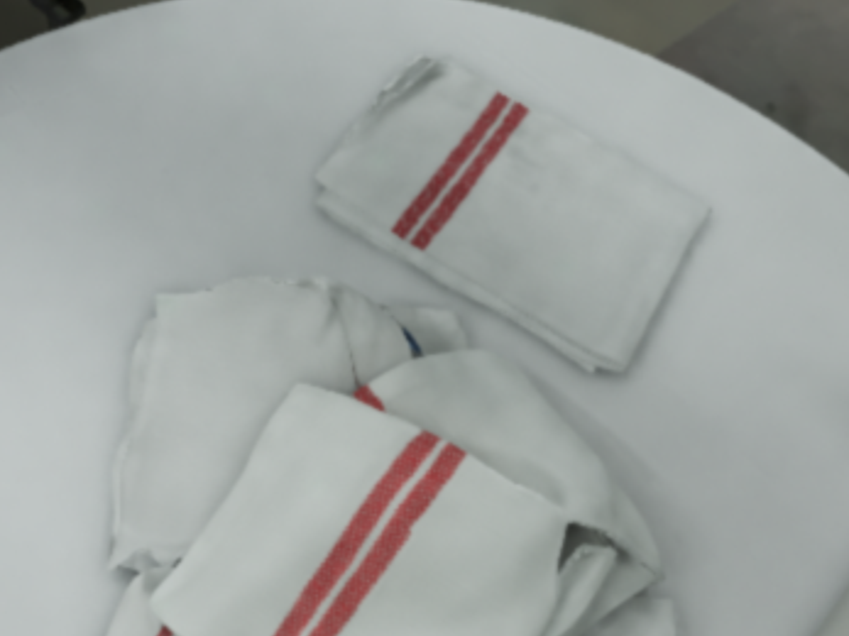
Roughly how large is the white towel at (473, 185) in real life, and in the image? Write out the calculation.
Real span ≈ 22.4 cm
Endpoints: (359, 118), (662, 296)
Apparent span = √((662 - 359)² + (296 - 118)²) = 351 px
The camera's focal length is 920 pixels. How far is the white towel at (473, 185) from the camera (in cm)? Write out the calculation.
Depth = focal length · real span / apparent span = 920 · 22.4 / 351 = 58.7 cm
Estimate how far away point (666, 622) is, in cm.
46.2
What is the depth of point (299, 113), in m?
0.619
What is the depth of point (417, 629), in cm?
40.9
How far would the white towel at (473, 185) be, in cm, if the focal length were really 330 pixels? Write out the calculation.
Depth = focal length · real span / apparent span = 330 · 22.4 / 351 = 21.1 cm
